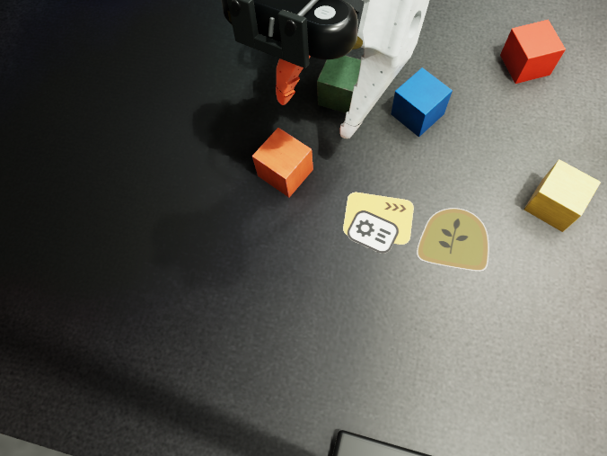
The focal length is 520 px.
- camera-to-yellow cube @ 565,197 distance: 33.1 cm
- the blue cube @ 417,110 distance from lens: 36.2 cm
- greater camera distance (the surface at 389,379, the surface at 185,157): the surface at 185,157
